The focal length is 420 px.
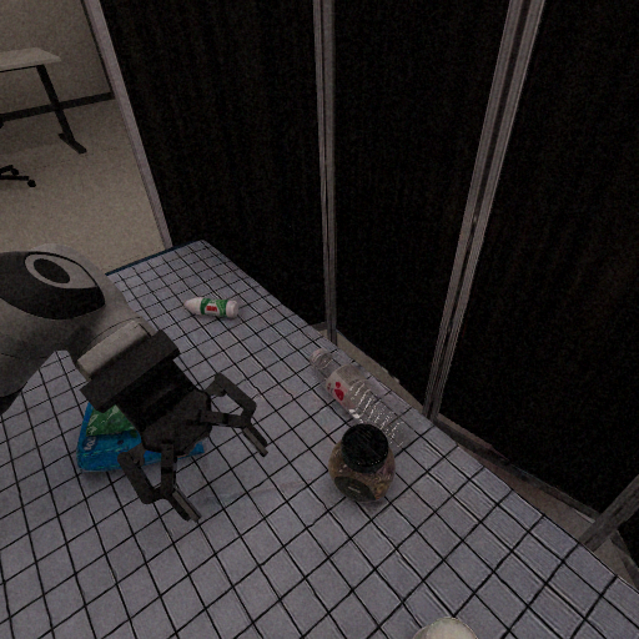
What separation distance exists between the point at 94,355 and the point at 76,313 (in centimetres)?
4.5

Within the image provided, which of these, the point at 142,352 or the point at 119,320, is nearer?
the point at 142,352

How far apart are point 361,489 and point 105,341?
1.216ft

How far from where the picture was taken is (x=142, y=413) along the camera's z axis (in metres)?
0.43

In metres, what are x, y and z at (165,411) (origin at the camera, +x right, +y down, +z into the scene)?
(-0.166, 0.099, 0.455)

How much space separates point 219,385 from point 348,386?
262 millimetres

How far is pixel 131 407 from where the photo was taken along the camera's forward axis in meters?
0.43

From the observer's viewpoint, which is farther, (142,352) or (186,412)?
(186,412)

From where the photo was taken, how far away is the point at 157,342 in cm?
41.3

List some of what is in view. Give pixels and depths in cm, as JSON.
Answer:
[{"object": "clear plastic bottle", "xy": [397, 433], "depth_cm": 61.3}, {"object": "white bottle", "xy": [216, 308], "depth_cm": 89.1}, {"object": "jar", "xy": [371, 482], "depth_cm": 54.9}]

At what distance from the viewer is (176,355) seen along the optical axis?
0.43 m

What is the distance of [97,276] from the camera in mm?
474

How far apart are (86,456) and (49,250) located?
32.1cm

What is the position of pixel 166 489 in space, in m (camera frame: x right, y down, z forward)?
(-0.155, 0.173, 0.429)

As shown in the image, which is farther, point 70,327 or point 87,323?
point 87,323

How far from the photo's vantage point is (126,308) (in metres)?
0.47

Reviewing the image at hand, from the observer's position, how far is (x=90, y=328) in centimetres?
43.6

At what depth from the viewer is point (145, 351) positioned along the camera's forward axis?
1.337ft
